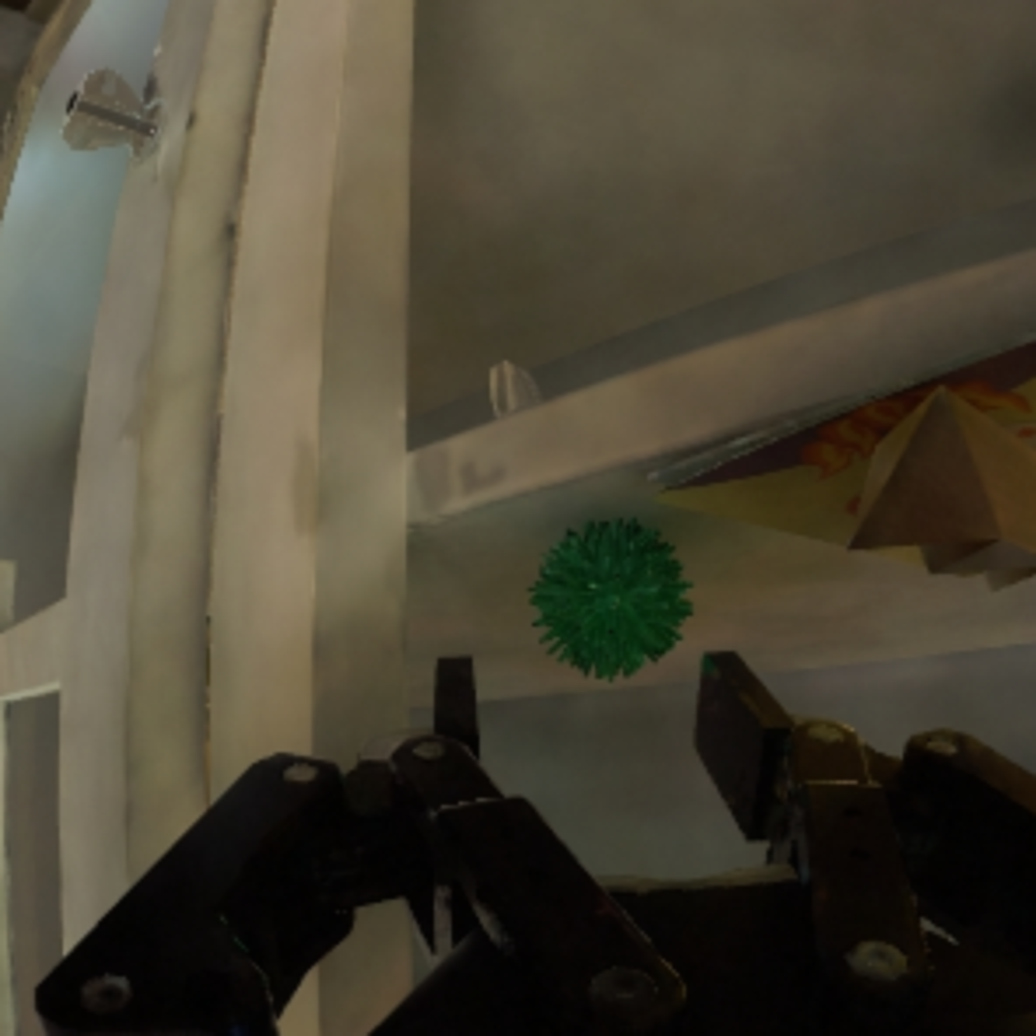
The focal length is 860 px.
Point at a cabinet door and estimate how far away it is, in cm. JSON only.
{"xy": [96, 757], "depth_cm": 20.8}
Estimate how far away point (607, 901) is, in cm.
8.3
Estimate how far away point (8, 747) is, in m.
0.316
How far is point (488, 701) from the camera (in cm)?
72.2
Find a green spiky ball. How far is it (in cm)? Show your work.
Position in the image: (610, 600)
Endpoints: (556, 546), (664, 654)
Size in the image = √((664 − 556)² + (654 − 546)²) = 153 px
Actual size ≈ 3.5 cm
Distance = focal length × actual size ÷ size in the image = 860 × 3.5 ÷ 153 = 19.7 cm
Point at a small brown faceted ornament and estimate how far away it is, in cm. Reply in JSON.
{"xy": [943, 477], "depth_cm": 11.7}
